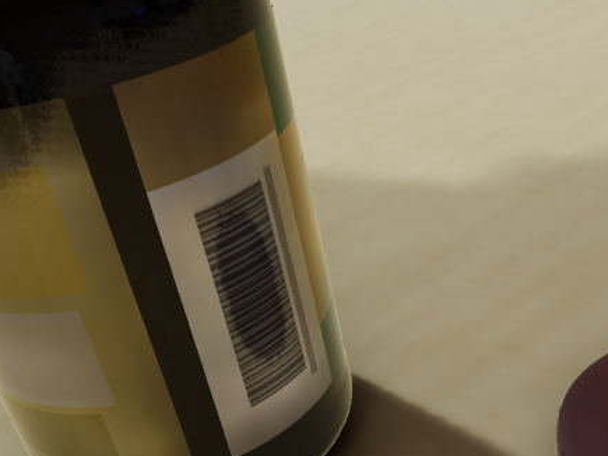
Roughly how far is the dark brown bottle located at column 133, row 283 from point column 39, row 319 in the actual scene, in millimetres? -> 11
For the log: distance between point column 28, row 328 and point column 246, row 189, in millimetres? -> 28
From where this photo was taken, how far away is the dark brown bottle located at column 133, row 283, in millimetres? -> 91
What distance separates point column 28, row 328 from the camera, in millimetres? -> 94
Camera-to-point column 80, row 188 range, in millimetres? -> 86
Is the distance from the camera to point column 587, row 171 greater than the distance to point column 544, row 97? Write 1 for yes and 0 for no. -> 0
